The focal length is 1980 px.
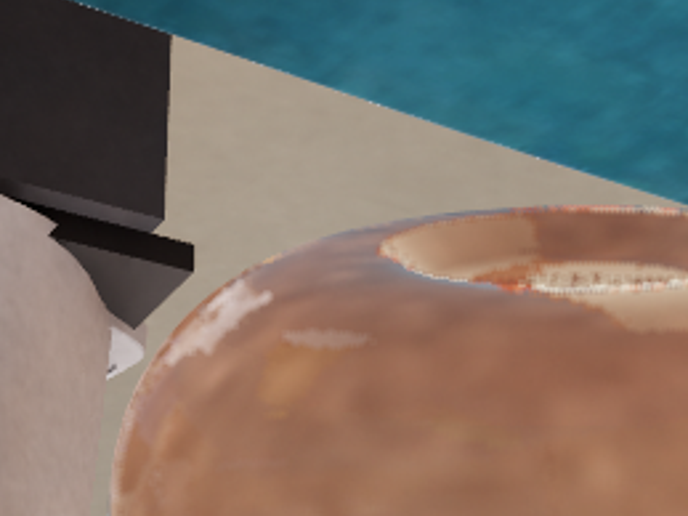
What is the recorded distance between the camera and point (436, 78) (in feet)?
1.841

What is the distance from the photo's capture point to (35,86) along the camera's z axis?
0.632 meters

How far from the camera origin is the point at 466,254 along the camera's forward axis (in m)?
0.152

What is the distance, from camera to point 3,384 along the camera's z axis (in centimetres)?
60.1

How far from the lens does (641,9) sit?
1.745 ft

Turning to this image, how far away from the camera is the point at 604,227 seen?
0.510 feet

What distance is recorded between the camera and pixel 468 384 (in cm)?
11.9

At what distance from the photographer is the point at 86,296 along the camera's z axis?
64.4 centimetres

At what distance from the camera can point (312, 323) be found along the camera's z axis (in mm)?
129
